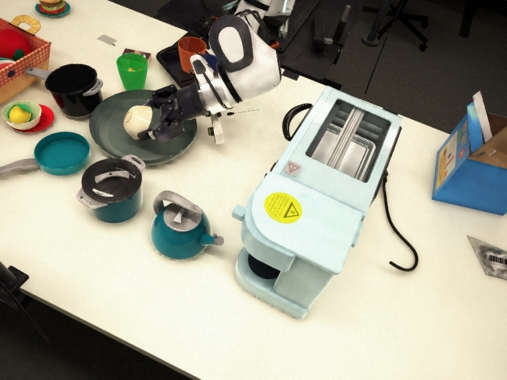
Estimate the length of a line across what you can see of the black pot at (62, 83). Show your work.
True size ≈ 11.8 cm
Edges: (52, 97), (87, 65)
Size in the image = √((87 − 52)² + (97 − 65)²) = 47 px
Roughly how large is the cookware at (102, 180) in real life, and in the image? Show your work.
True size ≈ 11.3 cm
Edges: (81, 180), (141, 180)
Size in the image = 141 − 81 = 60 px
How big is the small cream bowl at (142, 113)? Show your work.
True size ≈ 7.5 cm
Edges: (127, 132), (149, 106)
Size in the image = √((149 − 127)² + (132 − 106)²) = 34 px
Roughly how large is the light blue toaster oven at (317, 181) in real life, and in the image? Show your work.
True size ≈ 47.4 cm
Edges: (256, 296), (362, 100)
Size in the image = √((362 − 256)² + (296 − 100)²) = 223 px
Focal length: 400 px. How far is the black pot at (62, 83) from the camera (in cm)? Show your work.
Depth = focal length × true size / size in the image = 400 × 11.8 / 47 = 100.4 cm
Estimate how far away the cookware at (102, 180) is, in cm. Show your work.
Depth = focal length × true size / size in the image = 400 × 11.3 / 60 = 75.3 cm
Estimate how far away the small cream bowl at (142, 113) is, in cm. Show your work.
Depth = focal length × true size / size in the image = 400 × 7.5 / 34 = 88.2 cm
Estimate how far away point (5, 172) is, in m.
0.83
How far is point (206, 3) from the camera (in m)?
1.41
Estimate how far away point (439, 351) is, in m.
0.77
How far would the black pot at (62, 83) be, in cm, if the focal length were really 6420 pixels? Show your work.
Depth = focal length × true size / size in the image = 6420 × 11.8 / 47 = 1611.8 cm
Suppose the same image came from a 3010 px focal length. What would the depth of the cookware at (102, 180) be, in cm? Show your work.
Depth = focal length × true size / size in the image = 3010 × 11.3 / 60 = 566.9 cm
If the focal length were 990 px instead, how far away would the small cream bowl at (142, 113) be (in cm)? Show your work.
Depth = focal length × true size / size in the image = 990 × 7.5 / 34 = 218.4 cm
